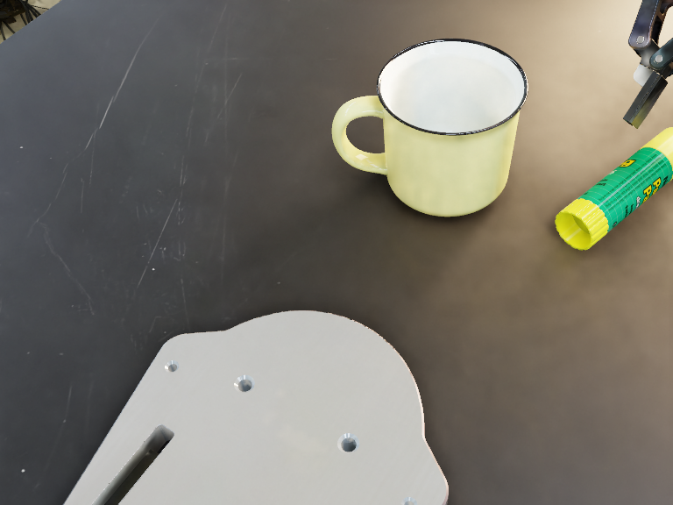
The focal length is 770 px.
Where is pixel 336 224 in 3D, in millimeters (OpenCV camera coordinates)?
(0, -19, 541)

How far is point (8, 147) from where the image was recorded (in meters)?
0.618

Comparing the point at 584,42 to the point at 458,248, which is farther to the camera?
the point at 584,42

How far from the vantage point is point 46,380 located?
1.566 feet

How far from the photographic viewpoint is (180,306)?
506mm

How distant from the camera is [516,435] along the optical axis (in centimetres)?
43.2

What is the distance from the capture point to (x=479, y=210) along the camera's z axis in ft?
1.769

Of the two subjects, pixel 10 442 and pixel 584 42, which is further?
pixel 584 42

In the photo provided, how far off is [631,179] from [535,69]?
6.40 inches

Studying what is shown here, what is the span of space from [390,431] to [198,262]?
0.189 m

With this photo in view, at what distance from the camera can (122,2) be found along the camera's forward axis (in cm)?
73.8

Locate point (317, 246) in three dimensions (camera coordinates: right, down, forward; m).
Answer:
(-0.013, -0.004, 0.529)

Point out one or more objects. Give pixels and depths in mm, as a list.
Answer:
- yellow cup (464, 138): 470 mm

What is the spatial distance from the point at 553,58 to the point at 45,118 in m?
0.423

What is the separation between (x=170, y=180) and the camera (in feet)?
1.906

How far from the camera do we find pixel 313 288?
0.507 metres

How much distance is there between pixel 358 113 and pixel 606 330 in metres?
0.207

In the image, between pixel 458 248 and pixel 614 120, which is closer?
pixel 458 248
